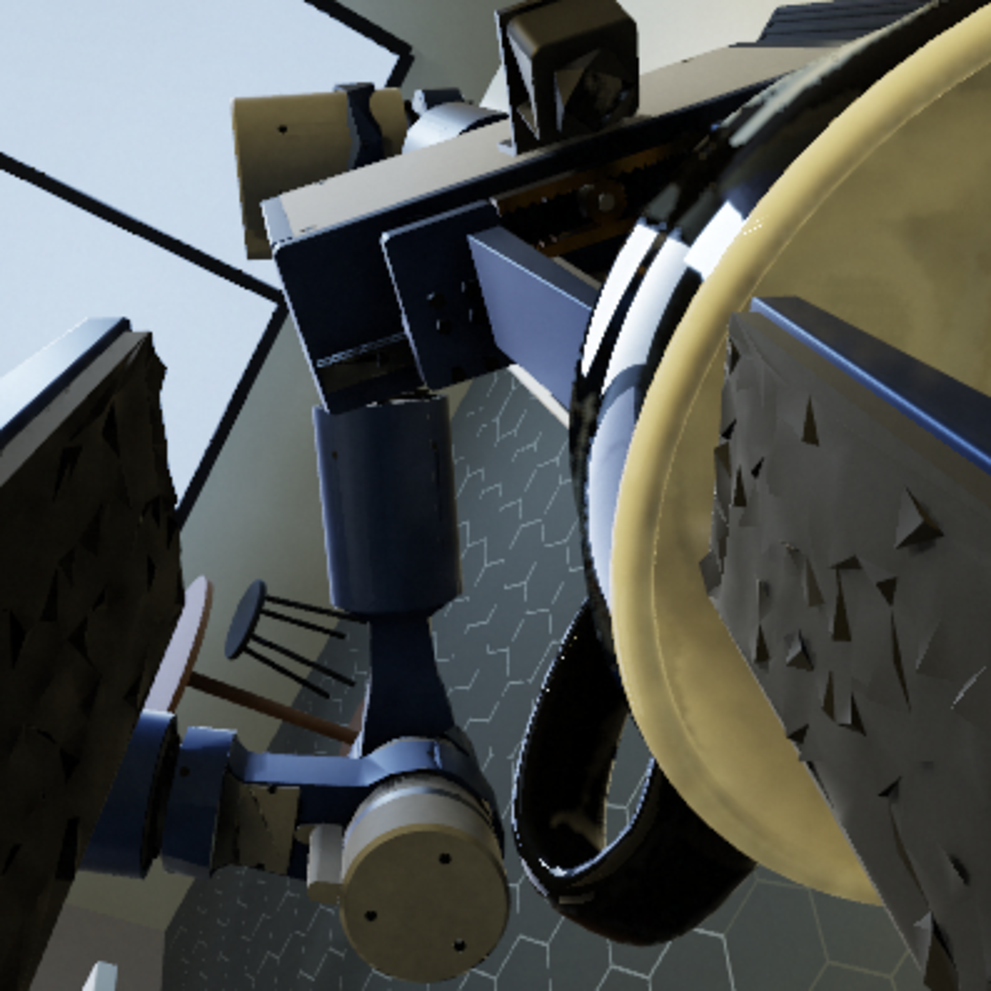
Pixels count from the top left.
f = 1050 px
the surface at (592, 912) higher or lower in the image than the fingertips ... lower
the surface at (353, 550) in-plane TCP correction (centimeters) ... left 2.4 / down 16.0
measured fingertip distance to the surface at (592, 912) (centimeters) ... 7.1
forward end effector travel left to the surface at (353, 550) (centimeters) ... 31.9
